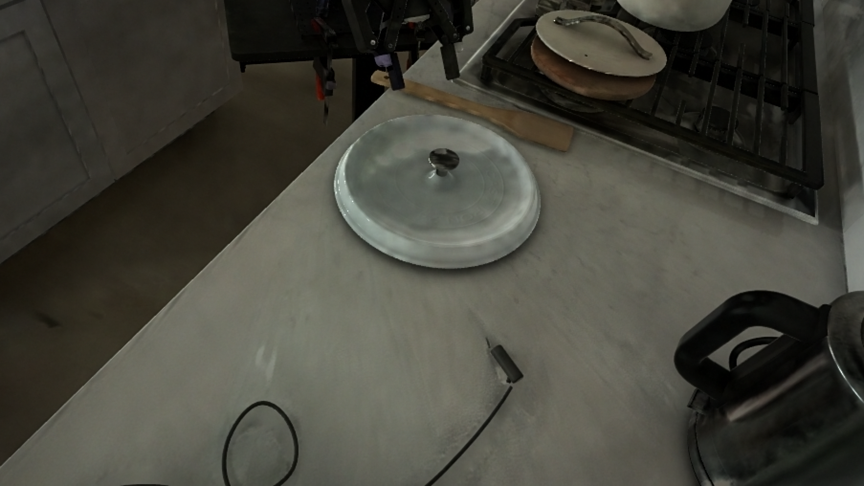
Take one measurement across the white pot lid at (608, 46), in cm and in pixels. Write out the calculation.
Actual size ~ 19.9 cm
Endpoints: (536, 22), (664, 65)
Apparent size = sqrt((664 - 536)**2 + (65 - 22)**2) = 135 px
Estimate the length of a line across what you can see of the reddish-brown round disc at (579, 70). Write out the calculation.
Actual size ~ 16.8 cm
Endpoints: (531, 55), (645, 92)
Apparent size = sqrt((645 - 531)**2 + (92 - 55)**2) = 120 px
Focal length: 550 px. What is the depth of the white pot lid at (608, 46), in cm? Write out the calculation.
Depth = focal length * actual size / apparent size = 550 * 19.9 / 135 = 81.1 cm
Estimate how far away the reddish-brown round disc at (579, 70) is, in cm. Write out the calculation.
Depth = focal length * actual size / apparent size = 550 * 16.8 / 120 = 77.0 cm
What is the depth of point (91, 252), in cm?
161.5
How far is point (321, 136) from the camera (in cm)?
210.7
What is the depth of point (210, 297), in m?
0.52
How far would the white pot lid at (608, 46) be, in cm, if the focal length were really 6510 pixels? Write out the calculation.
Depth = focal length * actual size / apparent size = 6510 * 19.9 / 135 = 959.6 cm
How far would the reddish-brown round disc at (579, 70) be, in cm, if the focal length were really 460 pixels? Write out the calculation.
Depth = focal length * actual size / apparent size = 460 * 16.8 / 120 = 64.4 cm
